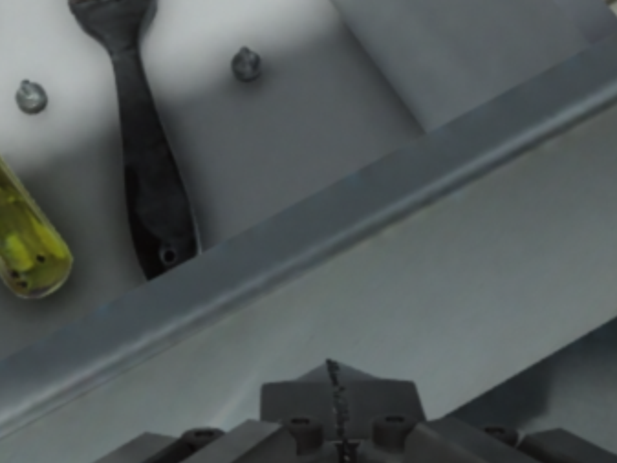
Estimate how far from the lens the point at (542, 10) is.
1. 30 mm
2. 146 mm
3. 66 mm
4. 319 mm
4
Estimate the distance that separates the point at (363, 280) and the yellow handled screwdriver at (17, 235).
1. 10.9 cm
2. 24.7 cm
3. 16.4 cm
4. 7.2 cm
3
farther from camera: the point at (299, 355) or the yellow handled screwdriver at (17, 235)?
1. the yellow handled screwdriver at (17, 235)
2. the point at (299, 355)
1
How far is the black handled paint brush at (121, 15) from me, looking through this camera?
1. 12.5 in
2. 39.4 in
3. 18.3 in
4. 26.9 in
3
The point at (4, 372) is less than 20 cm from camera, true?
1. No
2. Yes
1
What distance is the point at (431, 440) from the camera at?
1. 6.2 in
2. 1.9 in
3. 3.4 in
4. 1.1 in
1
